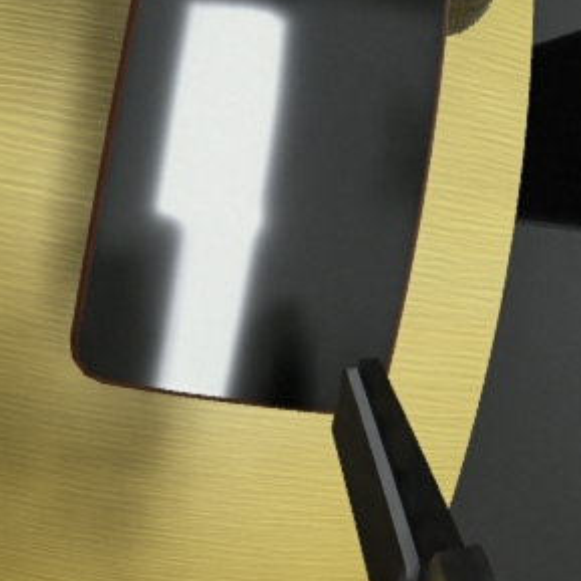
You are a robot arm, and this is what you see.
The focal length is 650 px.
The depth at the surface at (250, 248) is 139mm.
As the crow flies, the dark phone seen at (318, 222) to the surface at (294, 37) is 41mm.
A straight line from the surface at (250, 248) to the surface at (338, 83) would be 41mm long.
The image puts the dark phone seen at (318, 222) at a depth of 142mm.
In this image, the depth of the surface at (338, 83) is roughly 138mm.
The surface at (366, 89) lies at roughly 140mm from the camera.
